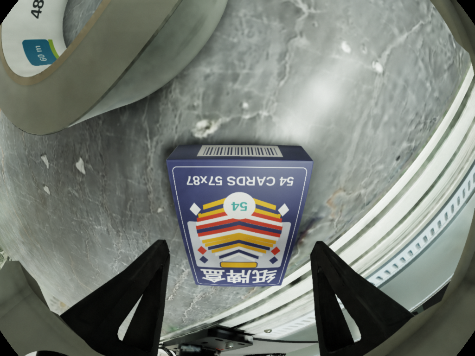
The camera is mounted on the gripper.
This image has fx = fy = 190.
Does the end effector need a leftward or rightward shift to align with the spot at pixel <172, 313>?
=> Left.
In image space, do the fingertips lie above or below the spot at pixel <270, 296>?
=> Above.
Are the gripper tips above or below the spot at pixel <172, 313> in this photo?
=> Above.
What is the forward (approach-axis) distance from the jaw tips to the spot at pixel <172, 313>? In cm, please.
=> 1.0 centimeters.
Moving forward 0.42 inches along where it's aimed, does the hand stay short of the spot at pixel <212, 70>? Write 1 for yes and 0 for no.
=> 1
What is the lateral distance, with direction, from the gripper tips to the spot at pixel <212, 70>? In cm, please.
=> 1.3 centimeters to the left.
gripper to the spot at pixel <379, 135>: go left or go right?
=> Right.
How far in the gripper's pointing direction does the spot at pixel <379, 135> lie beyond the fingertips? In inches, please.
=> 0.9 inches.
